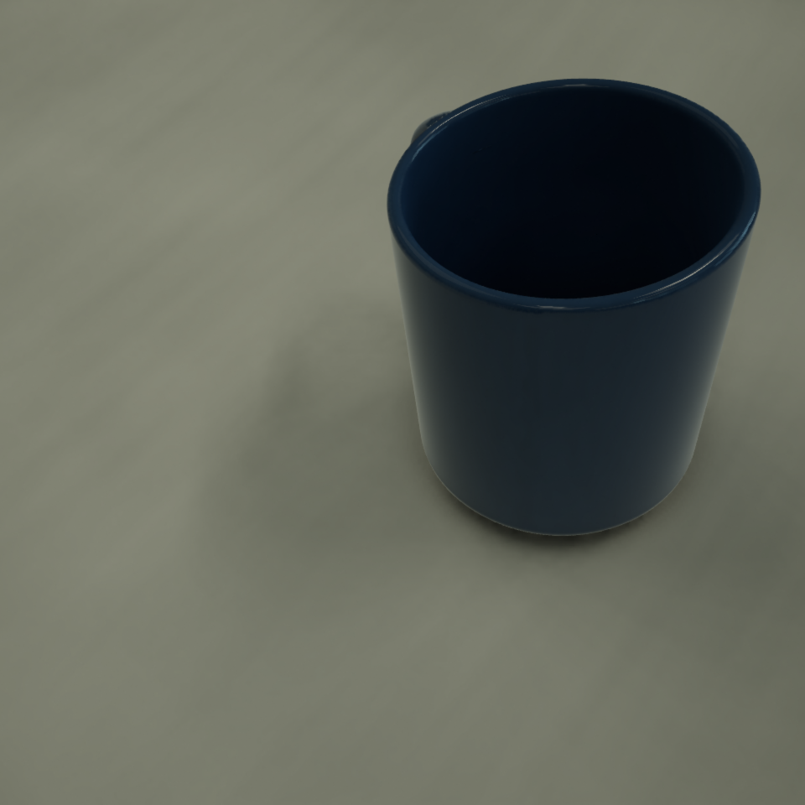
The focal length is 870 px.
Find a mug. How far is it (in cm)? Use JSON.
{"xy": [589, 407], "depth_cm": 19.3}
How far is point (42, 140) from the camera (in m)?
0.42
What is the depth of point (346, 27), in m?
0.44
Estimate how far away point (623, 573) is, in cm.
23.5
